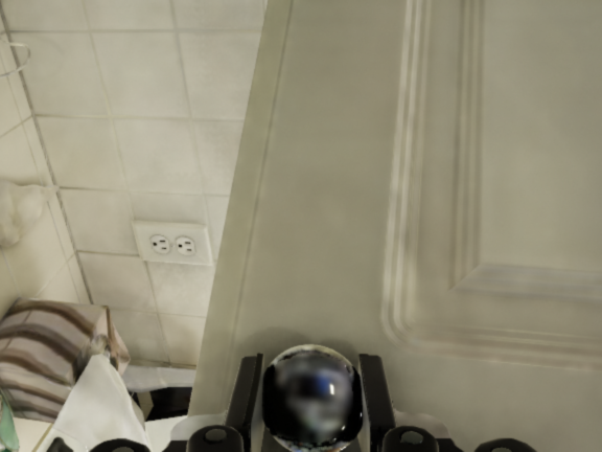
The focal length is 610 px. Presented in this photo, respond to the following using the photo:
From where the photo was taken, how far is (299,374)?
0.17 meters

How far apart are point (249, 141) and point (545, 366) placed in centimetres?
12.8

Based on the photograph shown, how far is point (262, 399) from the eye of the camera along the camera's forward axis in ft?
0.55

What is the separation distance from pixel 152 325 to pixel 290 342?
2.789ft

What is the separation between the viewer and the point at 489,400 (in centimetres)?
17.6

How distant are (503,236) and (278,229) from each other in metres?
0.07

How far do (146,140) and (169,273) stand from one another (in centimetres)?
21.9

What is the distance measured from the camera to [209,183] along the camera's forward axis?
32.70 inches

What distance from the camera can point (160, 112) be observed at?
788 mm

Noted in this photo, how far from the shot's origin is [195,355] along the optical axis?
101.5 cm

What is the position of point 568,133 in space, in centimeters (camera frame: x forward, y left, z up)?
(20.5, -9.0, 3.1)

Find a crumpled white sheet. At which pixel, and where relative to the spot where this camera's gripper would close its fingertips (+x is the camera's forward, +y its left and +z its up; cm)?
(9, 212), offset (59.2, 36.7, 6.3)

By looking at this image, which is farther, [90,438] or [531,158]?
[90,438]

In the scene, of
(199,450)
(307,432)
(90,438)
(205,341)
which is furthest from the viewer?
(90,438)

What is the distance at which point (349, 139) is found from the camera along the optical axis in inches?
8.62

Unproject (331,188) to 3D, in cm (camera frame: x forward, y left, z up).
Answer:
(21.2, -1.1, 1.3)

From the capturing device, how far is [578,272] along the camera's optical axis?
0.611 ft

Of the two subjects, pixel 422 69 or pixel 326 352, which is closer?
pixel 326 352
